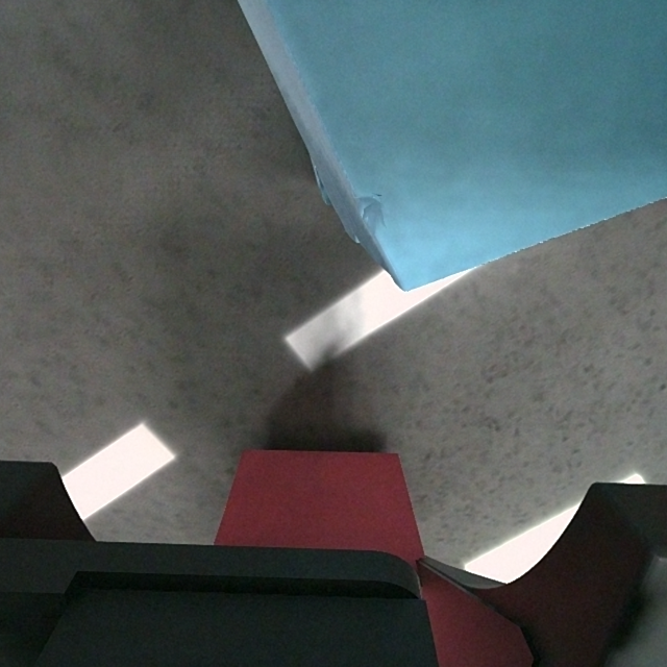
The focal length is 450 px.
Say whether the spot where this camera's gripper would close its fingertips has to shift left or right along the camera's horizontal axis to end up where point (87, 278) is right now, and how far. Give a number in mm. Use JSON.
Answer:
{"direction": "left", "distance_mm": 80}

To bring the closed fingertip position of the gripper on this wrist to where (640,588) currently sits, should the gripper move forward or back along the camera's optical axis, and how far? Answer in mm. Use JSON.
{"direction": "back", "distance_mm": 106}

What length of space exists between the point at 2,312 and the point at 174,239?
6.9cm

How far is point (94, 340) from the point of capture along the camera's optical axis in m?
0.166

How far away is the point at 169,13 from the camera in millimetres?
132

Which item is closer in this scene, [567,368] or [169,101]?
[169,101]

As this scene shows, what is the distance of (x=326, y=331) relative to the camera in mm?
167

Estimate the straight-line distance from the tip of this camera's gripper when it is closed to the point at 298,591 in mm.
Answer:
124

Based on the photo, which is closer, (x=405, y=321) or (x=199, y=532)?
(x=405, y=321)

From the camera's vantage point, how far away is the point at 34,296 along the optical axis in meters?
0.159

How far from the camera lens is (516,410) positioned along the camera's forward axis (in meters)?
0.181

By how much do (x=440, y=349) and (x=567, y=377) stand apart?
2.08 inches

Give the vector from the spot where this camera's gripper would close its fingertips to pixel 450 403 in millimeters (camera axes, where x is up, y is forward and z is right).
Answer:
(46, 28, 53)

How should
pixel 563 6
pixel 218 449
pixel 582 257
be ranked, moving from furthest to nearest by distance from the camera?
pixel 218 449 → pixel 582 257 → pixel 563 6

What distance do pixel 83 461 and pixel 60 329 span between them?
0.057 meters

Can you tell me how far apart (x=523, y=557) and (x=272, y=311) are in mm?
162

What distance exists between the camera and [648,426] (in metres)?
0.185

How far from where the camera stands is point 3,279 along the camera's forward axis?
157 millimetres

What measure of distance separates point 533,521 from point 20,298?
22.6 cm

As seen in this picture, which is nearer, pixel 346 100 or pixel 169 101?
pixel 346 100

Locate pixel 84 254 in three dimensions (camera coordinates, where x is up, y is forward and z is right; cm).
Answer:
(2.7, 15.5, -8.6)

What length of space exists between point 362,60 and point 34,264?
0.162 metres

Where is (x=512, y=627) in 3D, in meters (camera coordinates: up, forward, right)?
(-0.045, 0.068, 0.027)

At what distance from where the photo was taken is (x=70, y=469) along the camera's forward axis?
18.4cm

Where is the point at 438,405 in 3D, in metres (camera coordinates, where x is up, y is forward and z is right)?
(-0.029, 0.179, 0.042)

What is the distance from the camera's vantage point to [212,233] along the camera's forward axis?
0.505ft

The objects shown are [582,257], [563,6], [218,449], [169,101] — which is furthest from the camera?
[218,449]
